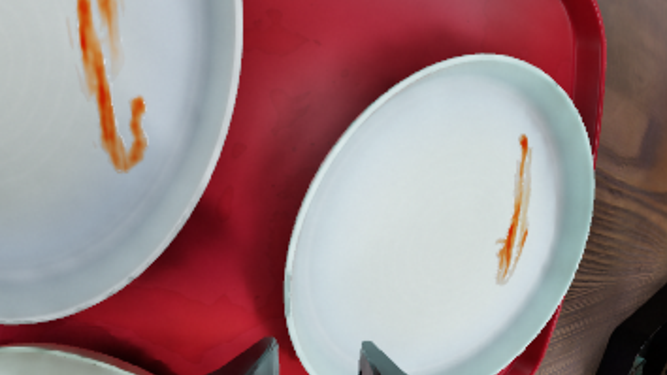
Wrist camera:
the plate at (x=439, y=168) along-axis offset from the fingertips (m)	0.06
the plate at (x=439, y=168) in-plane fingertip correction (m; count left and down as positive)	[-0.05, -0.05]
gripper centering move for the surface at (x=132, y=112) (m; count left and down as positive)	[+0.06, -0.08]
